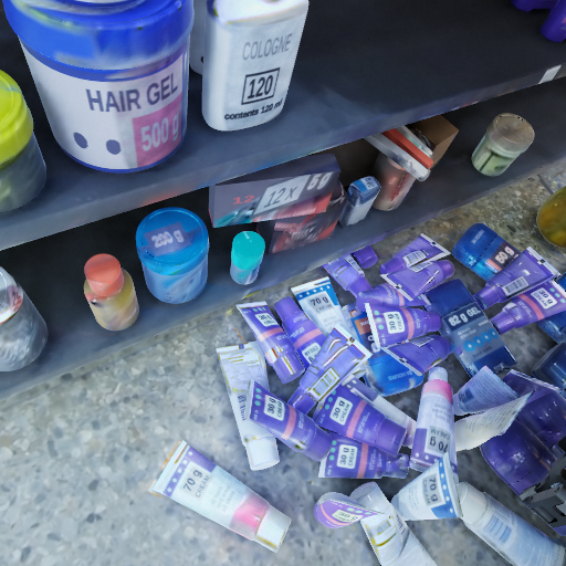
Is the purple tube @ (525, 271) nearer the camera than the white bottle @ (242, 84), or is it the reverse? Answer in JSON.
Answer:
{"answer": "white bottle"}
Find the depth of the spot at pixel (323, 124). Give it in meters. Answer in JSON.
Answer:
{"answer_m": 0.346}
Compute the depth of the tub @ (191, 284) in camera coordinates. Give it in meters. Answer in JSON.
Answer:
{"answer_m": 0.447}
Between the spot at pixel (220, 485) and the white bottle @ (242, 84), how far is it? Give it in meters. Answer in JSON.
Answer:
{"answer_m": 0.341}
